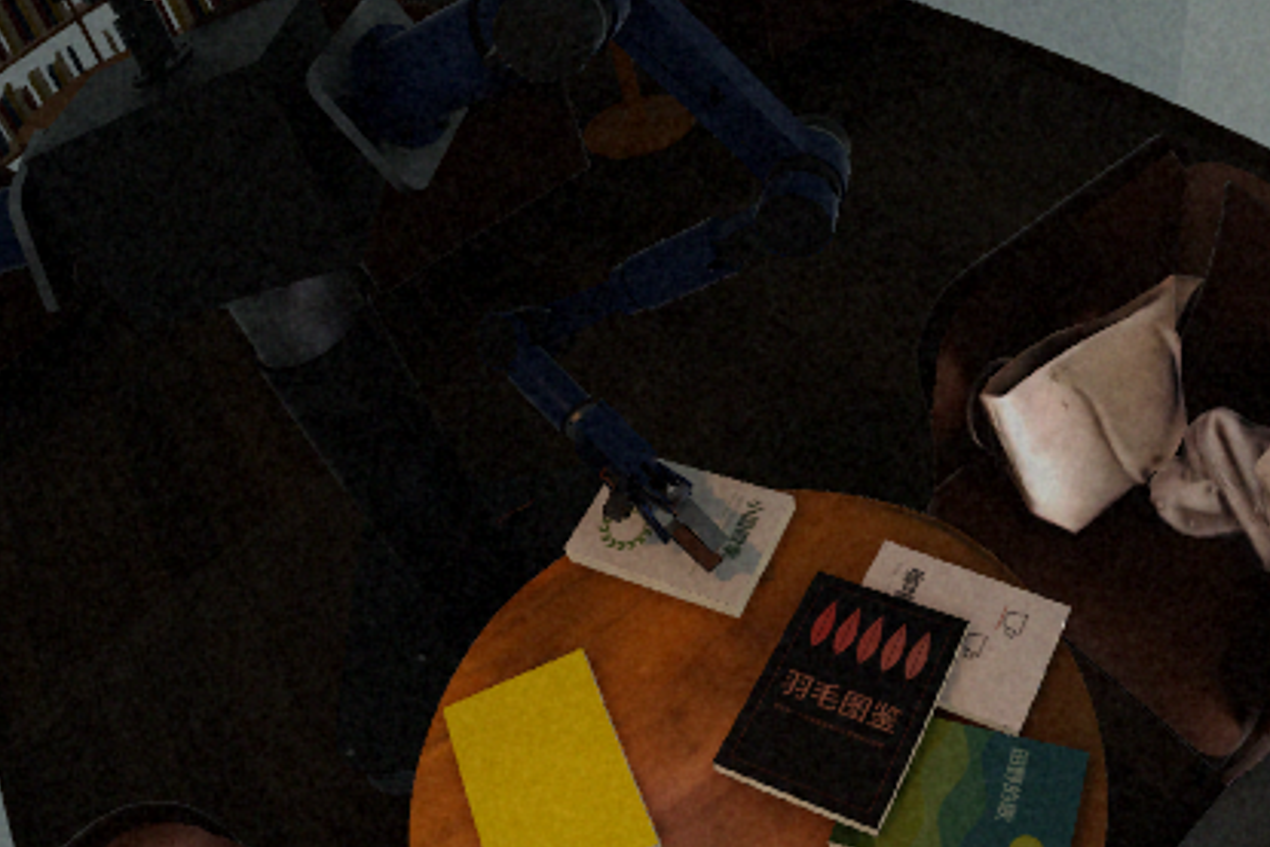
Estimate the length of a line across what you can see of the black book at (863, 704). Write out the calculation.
True size ≈ 16.5 cm
Endpoints: (768, 663), (923, 731)
Size in the image = √((923 − 768)² + (731 − 663)²) = 169 px
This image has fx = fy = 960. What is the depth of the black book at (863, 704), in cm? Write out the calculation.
Distance from the camera = focal length × true size ÷ size in the image = 960 × 16.5 ÷ 169 = 93.7 cm
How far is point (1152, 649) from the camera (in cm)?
126.6
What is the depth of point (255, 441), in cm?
239.4
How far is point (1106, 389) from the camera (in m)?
1.324
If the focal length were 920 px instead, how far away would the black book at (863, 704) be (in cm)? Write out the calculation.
Distance from the camera = focal length × true size ÷ size in the image = 920 × 16.5 ÷ 169 = 89.8 cm
